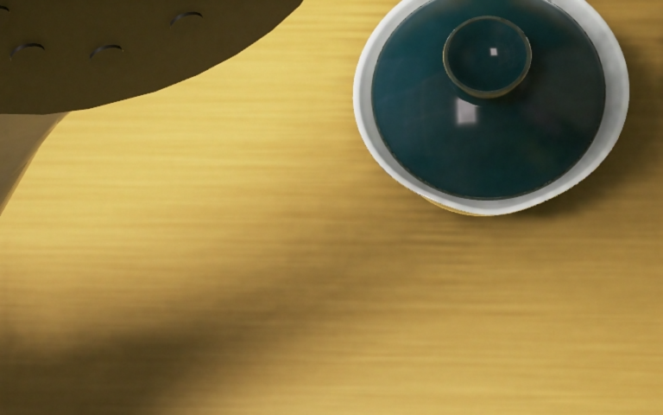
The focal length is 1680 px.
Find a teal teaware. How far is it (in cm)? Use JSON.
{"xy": [483, 140], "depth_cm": 51.6}
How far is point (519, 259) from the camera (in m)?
0.562
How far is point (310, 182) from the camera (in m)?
0.578
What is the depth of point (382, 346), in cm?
55.5
